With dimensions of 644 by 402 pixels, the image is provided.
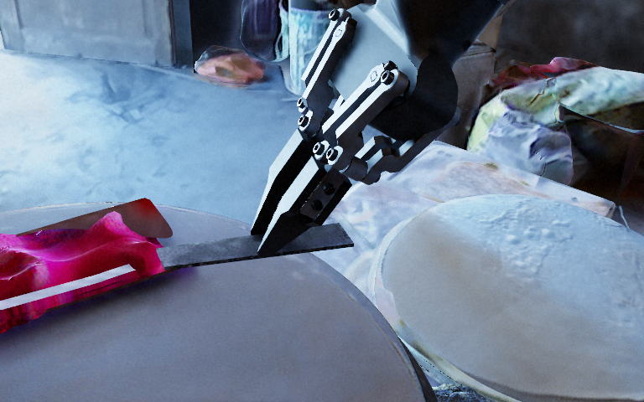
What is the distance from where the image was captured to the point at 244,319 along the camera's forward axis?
0.41m

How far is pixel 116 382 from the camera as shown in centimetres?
36.3

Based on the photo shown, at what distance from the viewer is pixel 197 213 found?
49.8 centimetres

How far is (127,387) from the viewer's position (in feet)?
1.18

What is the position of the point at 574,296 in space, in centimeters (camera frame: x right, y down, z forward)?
(28.6, 10.8, 82.4)

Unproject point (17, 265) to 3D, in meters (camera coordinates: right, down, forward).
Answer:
(-0.172, 0.036, 0.410)

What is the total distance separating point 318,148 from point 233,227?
17.0 cm

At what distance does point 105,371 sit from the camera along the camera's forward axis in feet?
1.21

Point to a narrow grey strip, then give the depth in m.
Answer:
(199, 252), 0.364 m

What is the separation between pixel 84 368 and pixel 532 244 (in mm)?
657

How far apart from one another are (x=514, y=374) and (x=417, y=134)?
1.559ft

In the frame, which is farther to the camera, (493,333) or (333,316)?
(493,333)

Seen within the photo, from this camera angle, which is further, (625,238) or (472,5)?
(625,238)

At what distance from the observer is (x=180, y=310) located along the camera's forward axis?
41.1cm

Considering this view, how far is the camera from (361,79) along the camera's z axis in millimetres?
328

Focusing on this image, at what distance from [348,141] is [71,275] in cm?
19.8

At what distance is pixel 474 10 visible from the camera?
305 millimetres

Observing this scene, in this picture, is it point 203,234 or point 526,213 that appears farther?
point 526,213
